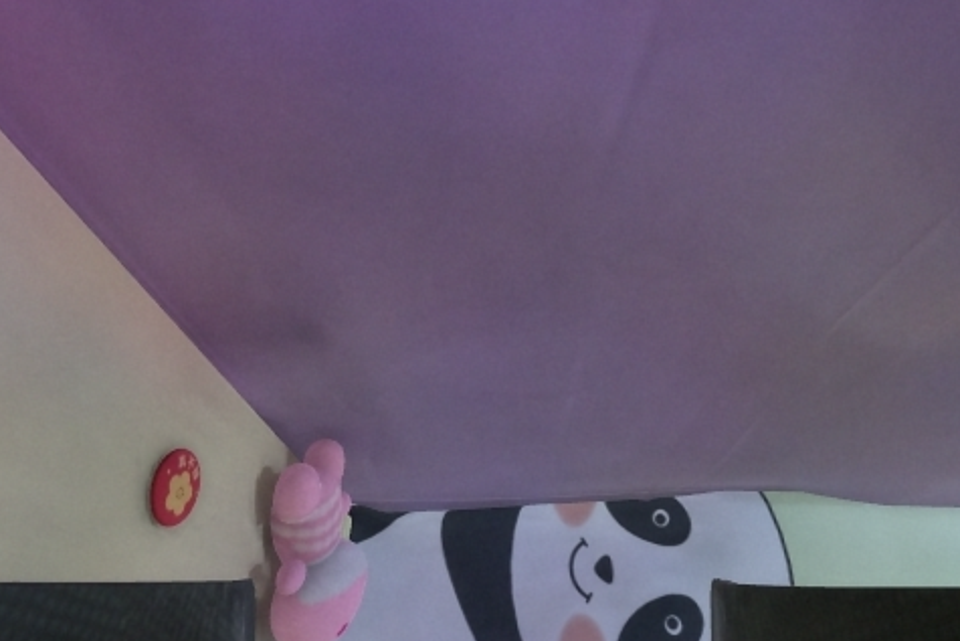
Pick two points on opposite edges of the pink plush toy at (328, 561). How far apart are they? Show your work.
Actual span: about 8.7 cm
Opposite edges: (280, 561), (365, 561)
Apparent span = 365 - 280 = 85 px
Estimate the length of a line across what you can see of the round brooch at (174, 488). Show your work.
Actual span: about 5.0 cm
Opposite edges: (174, 449), (174, 525)
Apparent span = 525 - 449 = 76 px
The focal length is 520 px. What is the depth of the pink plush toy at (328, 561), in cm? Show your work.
Distance = focal length * actual span / apparent span = 520 * 8.7 / 85 = 53.2 cm
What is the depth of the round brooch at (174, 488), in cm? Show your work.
Distance = focal length * actual span / apparent span = 520 * 5.0 / 76 = 34.2 cm
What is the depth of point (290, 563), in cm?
46.4
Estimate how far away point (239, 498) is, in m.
0.44
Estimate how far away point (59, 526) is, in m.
0.26
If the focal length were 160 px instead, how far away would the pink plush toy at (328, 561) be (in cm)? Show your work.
Distance = focal length * actual span / apparent span = 160 * 8.7 / 85 = 16.4 cm
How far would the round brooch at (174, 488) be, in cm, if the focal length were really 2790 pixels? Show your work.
Distance = focal length * actual span / apparent span = 2790 * 5.0 / 76 = 183.6 cm
